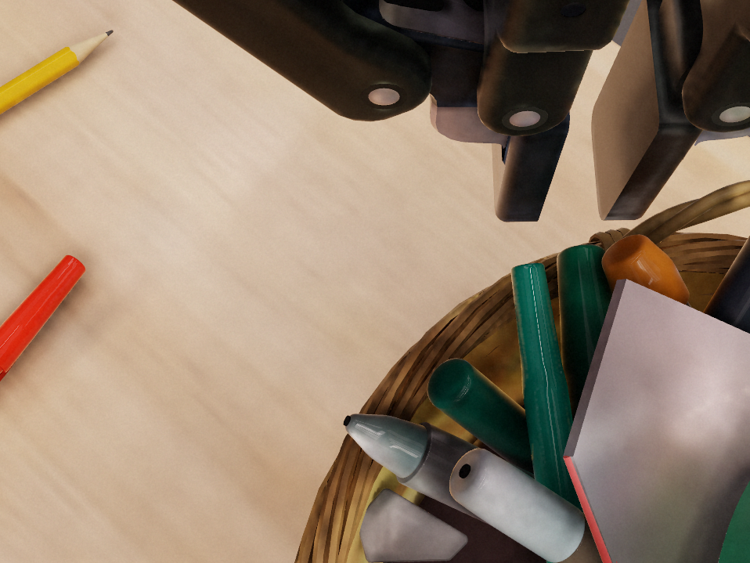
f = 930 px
**Question:** What tool-frame translation puts the tip on the yellow pencil near (x=24, y=87) in inches?
**Answer:** 6.1 inches left, then 3.7 inches up, then 4.9 inches forward

**Question:** Pick whichever of the point at (x=362, y=238) and the point at (x=189, y=28) is closer to the fingertips.
**Answer:** The point at (x=362, y=238)

**Question:** What is the Euclidean distance from the gripper fingertips to the point at (x=355, y=232) in inches?
**Answer:** 6.1 inches

